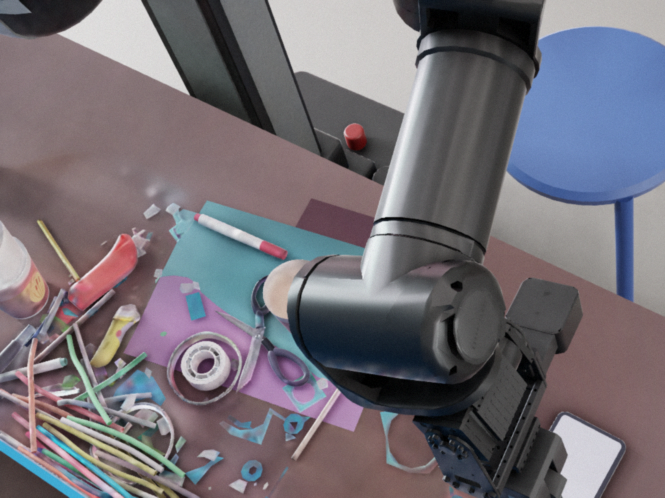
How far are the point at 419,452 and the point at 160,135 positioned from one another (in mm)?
549

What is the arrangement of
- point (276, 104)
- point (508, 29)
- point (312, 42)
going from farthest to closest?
point (312, 42)
point (276, 104)
point (508, 29)

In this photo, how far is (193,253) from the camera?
1245mm

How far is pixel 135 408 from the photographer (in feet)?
3.806

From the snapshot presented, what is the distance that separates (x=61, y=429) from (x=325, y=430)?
0.305 metres

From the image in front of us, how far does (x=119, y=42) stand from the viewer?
8.035 feet

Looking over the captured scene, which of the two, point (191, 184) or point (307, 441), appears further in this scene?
point (191, 184)

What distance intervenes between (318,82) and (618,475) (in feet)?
3.528

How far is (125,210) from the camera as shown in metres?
1.296

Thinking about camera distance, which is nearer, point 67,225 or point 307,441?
point 307,441

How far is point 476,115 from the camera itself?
650 millimetres

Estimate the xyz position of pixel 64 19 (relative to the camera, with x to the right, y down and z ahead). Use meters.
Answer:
(-0.269, -0.230, 1.036)

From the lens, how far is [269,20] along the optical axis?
140.0 cm

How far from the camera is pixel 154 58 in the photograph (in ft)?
7.885

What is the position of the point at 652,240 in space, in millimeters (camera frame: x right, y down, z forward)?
(605, -15, 1948)

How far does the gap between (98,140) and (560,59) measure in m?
0.741

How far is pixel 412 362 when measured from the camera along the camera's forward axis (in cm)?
61.3
